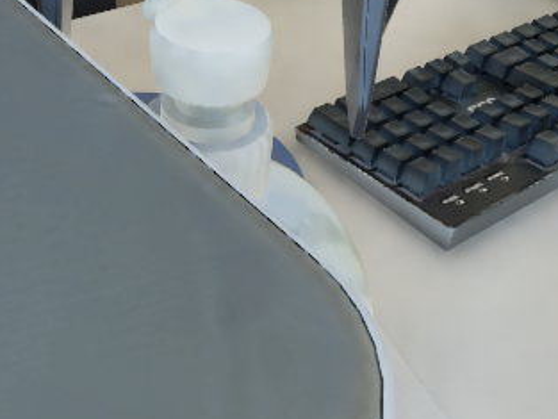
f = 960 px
Prompt: From point (293, 123), how far is point (448, 380)?
A. 14.5 centimetres B. 21.4 centimetres C. 31.7 centimetres D. 47.0 centimetres
Response: B

Prompt: distance from camera to point (318, 393)?
A. 10.2 centimetres B. 5.5 centimetres
Response: A

Prompt: Range to point (448, 380)?
A. 46.1 centimetres B. 73.7 centimetres
Response: A

